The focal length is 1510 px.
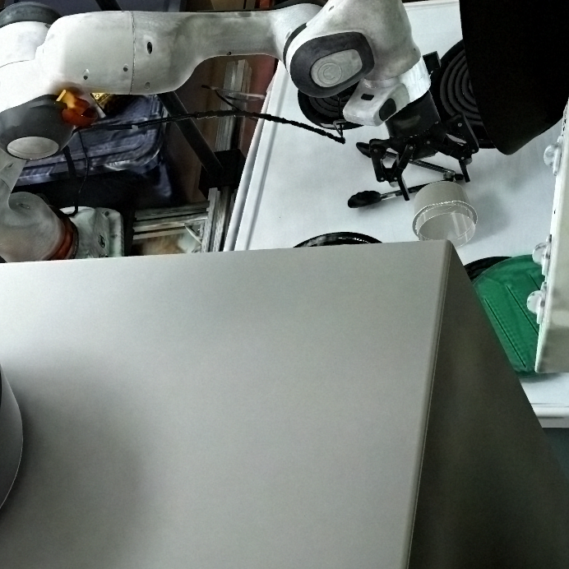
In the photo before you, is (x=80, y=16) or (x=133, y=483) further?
(x=80, y=16)

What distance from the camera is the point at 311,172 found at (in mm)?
2374

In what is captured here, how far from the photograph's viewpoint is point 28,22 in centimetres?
200.8

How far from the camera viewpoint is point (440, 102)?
7.763ft

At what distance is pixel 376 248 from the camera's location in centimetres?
129.8

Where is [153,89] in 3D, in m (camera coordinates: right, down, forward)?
(-0.172, -0.256, 1.972)

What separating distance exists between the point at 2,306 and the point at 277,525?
0.386 meters

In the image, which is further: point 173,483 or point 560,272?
point 560,272

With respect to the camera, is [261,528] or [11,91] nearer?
[261,528]

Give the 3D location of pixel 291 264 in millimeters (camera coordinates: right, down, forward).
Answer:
(6, -18, 1321)

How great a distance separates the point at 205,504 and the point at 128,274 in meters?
0.260

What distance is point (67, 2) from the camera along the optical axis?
8.978ft

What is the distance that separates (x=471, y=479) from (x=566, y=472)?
88.8 cm

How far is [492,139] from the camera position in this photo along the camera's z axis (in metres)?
1.296

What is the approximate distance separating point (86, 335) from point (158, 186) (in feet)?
3.997

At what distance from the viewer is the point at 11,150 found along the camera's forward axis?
1.992 metres

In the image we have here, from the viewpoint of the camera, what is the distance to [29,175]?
254.2 cm

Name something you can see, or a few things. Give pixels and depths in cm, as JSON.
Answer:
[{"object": "burner", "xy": [457, 108], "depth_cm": 232.3}, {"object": "translucent tub", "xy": [432, 223], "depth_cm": 222.6}]
